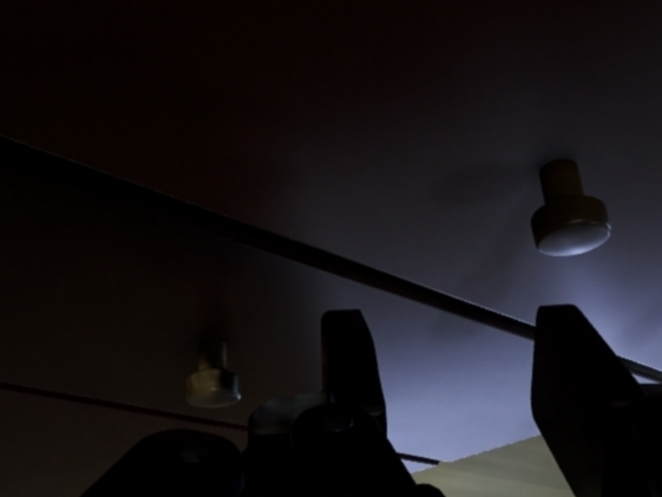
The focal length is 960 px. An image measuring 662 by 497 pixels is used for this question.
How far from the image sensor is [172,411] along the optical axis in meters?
0.324

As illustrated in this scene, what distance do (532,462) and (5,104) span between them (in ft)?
5.039

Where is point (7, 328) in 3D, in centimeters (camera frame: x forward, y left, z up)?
(24.9, 8.5, -2.1)

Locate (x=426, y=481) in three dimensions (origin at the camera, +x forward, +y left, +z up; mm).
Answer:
(1390, -138, -337)

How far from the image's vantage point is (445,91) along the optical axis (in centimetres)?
17.3

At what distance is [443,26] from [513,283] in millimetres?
110

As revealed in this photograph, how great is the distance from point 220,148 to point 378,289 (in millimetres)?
78

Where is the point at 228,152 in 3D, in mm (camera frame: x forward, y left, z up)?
(185, 20, 18)

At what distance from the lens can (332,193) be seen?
202 millimetres

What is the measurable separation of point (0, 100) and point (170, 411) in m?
0.179

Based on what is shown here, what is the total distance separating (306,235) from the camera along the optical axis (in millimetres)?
218

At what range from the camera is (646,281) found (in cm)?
25.9

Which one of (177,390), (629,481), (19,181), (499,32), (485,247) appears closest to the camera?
(629,481)

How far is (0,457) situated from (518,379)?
19.4 centimetres

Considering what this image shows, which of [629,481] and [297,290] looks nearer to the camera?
[629,481]

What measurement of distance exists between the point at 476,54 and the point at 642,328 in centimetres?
15.5

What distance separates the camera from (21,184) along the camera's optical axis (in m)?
0.187

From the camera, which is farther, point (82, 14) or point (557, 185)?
point (557, 185)

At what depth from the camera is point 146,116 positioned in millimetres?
172

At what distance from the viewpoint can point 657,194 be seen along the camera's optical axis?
21.5 cm

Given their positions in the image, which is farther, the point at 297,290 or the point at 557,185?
the point at 297,290

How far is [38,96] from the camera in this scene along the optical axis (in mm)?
164

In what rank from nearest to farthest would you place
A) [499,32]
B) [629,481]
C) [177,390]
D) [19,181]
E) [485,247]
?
[629,481]
[499,32]
[19,181]
[485,247]
[177,390]
